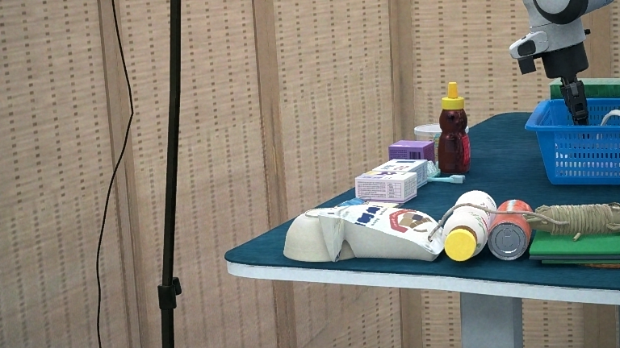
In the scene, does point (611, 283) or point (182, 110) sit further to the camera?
point (182, 110)

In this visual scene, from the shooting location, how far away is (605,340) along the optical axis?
3655 millimetres

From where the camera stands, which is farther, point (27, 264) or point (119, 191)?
point (119, 191)

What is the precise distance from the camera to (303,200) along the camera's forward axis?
3376 millimetres

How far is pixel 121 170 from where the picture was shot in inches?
112.08

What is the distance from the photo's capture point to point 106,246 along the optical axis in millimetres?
2817

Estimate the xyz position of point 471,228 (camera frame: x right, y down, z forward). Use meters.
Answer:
(0.216, 0.073, 1.911)

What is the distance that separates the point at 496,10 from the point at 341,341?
91.0cm

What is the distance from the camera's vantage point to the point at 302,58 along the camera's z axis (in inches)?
131.76

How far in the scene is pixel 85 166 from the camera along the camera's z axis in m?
2.753

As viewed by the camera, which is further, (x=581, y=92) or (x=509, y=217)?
(x=581, y=92)

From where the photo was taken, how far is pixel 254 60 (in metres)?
3.209

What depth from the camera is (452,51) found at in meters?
3.605

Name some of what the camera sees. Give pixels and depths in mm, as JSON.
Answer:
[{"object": "white bag", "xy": [341, 222], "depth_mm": 1953}, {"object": "brown bottle", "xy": [450, 123], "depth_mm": 2532}, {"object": "light stand", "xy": [169, 304], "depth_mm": 2430}, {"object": "red can", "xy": [502, 244], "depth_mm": 1921}, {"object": "blue basket", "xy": [555, 130], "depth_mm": 2348}]

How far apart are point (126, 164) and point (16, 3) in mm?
450

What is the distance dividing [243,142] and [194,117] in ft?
0.593

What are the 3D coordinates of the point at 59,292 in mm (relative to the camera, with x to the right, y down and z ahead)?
(-472, 222, 2683)

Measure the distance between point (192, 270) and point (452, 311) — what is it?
92.5 cm
